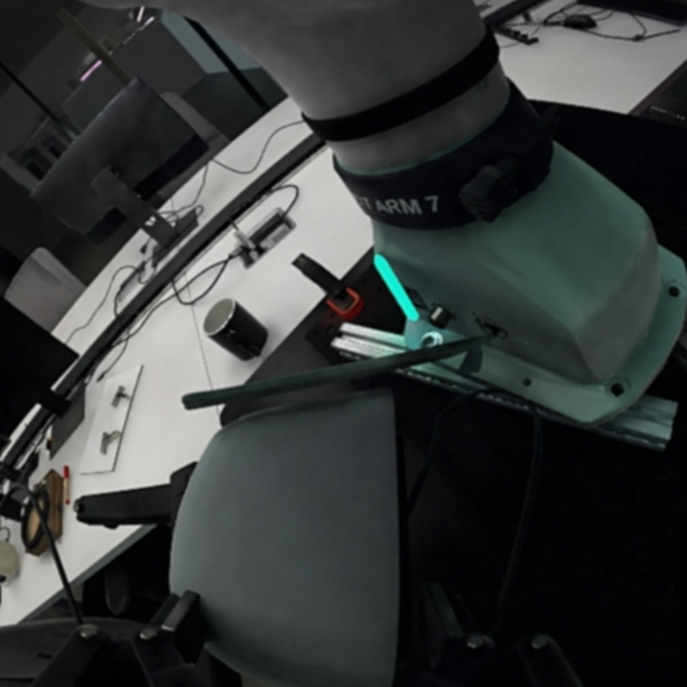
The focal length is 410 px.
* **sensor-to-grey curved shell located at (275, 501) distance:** 15.6cm
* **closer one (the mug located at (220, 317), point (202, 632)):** point (202, 632)
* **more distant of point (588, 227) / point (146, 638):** point (588, 227)
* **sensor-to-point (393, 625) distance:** 11.8cm
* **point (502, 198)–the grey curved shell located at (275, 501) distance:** 15.7cm
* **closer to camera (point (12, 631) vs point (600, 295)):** point (600, 295)
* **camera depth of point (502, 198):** 16.0cm
